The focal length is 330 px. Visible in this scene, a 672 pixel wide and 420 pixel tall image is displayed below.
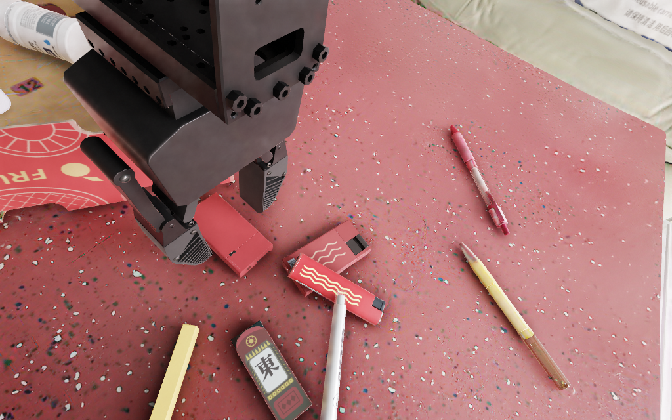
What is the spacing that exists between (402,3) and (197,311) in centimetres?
53.9

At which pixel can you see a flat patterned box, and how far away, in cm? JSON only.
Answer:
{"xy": [281, 378], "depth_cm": 21.8}

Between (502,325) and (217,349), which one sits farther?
(502,325)

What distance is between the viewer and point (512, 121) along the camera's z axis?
42.3 cm

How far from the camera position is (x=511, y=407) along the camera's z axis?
247 millimetres

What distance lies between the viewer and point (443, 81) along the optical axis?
440 millimetres

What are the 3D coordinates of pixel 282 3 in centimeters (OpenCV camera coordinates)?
(-1.3, -5.2, 8.2)

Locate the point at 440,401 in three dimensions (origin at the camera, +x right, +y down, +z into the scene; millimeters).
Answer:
(77, 140, 240)

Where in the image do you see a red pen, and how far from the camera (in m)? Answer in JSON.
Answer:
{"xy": [472, 168], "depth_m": 0.357}

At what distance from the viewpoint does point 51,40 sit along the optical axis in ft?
0.971

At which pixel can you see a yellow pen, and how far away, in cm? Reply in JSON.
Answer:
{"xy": [507, 306], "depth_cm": 28.0}

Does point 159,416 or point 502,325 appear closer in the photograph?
point 159,416

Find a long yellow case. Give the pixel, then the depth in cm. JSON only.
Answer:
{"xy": [167, 408], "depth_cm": 19.5}

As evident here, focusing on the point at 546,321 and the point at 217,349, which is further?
the point at 546,321

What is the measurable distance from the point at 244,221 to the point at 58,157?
0.413 feet

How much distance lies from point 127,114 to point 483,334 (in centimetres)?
28.7

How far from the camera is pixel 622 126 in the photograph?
461mm

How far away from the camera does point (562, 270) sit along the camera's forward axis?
321mm

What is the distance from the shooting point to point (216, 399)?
0.215m

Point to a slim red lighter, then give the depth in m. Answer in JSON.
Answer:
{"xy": [307, 277], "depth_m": 0.245}

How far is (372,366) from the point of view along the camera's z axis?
0.243m

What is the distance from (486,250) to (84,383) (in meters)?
0.331

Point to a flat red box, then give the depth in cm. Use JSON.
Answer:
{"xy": [218, 220], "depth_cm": 26.6}
